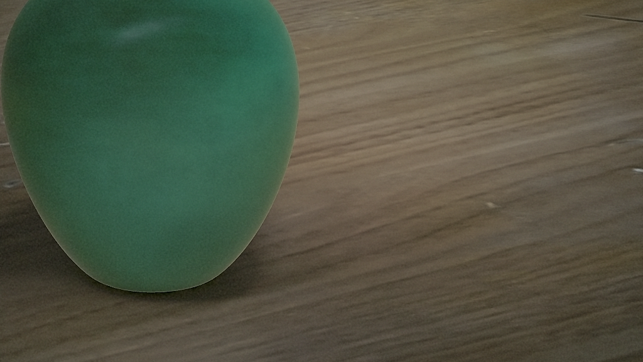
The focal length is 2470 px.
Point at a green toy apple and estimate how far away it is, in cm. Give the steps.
Position in the image: (119, 161)
Edges: (10, 146), (293, 146)
Size in the image = 293 − 10 = 283 px
Actual size ≈ 6.6 cm
Distance = focal length × actual size ÷ size in the image = 2470 × 6.6 ÷ 283 = 57.6 cm
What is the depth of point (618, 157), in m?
0.691
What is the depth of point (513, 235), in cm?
64.0
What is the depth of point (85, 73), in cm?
55.6
